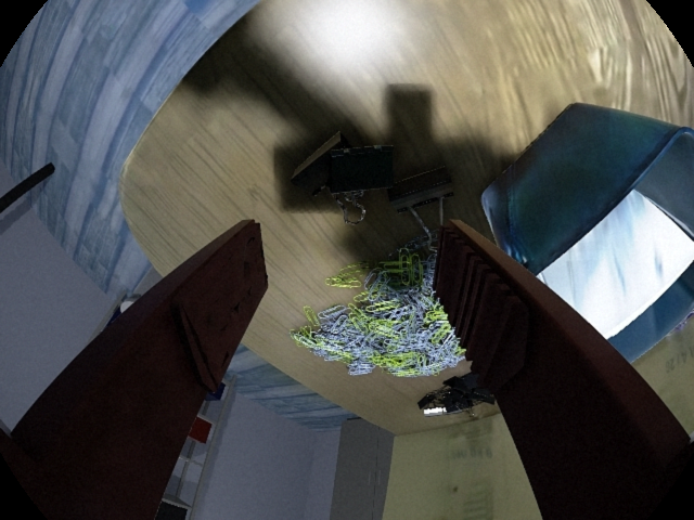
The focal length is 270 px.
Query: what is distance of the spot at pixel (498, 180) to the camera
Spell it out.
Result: One hundred fifty-three millimetres.
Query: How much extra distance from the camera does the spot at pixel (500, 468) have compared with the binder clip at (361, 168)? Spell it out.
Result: One hundred eighty-eight millimetres.
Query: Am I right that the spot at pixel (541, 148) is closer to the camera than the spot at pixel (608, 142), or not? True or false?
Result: False.
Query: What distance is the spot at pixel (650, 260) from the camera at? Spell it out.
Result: One hundred one millimetres.
